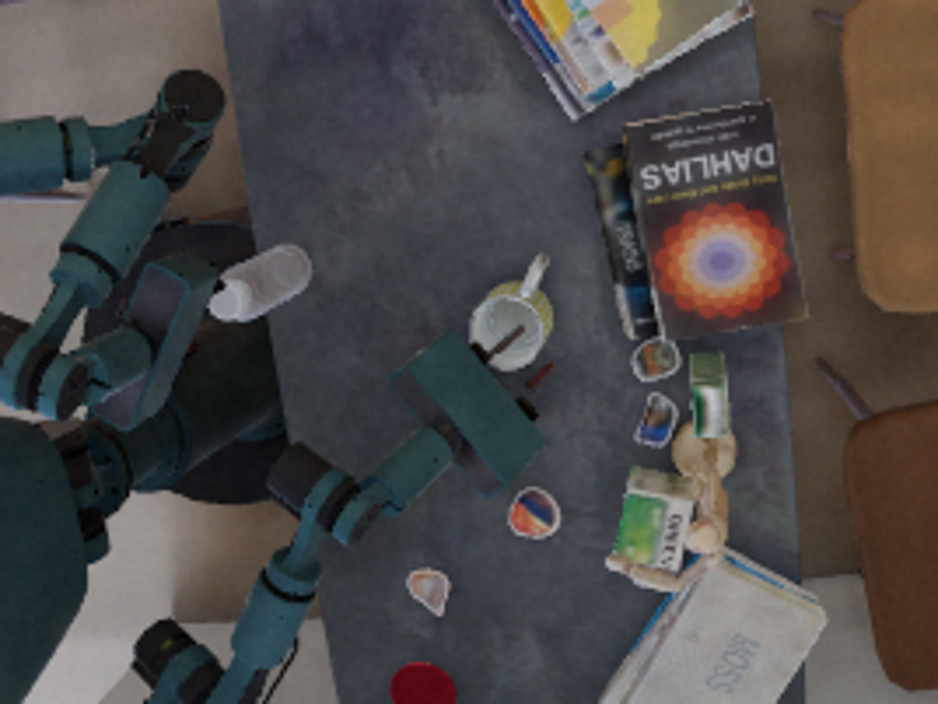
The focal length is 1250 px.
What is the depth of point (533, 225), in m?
1.366
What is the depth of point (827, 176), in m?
1.987
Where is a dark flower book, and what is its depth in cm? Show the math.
Pixel: (726, 204)
Edges: (696, 112), (732, 328)
Size in pixels = sqrt((732 - 696)^2 + (328 - 112)^2) = 219 px
Actual size ≈ 23.0 cm
Distance = focal length * actual size / size in pixels = 1250 * 23.0 / 219 = 131.3 cm
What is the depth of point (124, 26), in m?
2.225
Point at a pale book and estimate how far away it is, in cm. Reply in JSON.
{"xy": [712, 639], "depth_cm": 132.6}
